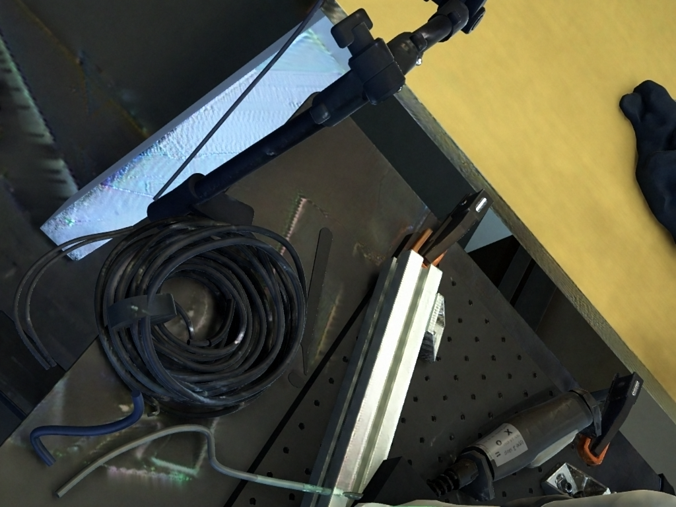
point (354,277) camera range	913 mm
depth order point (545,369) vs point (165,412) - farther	point (545,369)
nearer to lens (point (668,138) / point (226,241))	point (226,241)
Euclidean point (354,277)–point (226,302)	139 mm
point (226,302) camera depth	823 mm
